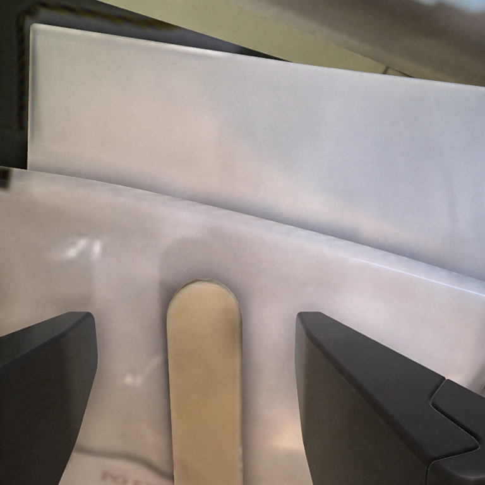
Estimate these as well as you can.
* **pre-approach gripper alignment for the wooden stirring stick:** Left by 0.1 centimeters, down by 1.9 centimeters
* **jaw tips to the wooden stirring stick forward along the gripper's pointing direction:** 0.6 centimeters
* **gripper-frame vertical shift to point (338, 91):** Up by 4.2 centimeters
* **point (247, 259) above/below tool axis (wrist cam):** Up by 0.9 centimeters
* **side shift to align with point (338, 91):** Right by 2.7 centimeters
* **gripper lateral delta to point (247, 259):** Right by 0.9 centimeters
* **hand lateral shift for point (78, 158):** Left by 2.6 centimeters
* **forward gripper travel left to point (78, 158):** 2.8 centimeters
